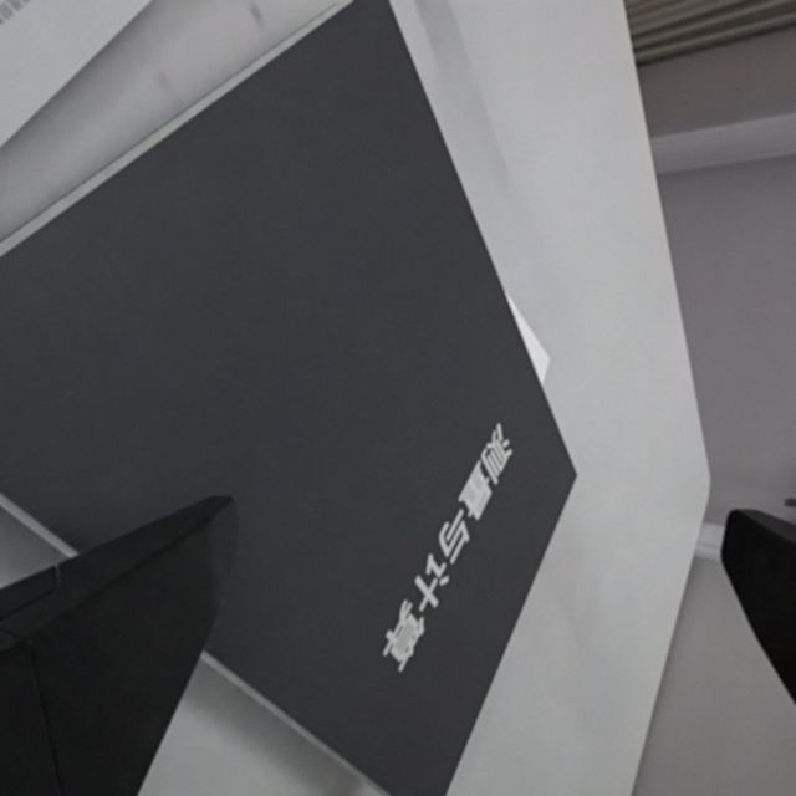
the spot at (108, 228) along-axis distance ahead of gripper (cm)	3.8
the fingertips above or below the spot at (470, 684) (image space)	above
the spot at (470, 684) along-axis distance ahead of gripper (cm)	11.6
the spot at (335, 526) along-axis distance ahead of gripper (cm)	7.3
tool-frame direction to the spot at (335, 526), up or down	down
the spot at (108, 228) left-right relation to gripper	left
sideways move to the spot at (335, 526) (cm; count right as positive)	-3.7
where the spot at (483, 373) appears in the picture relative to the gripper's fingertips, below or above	above
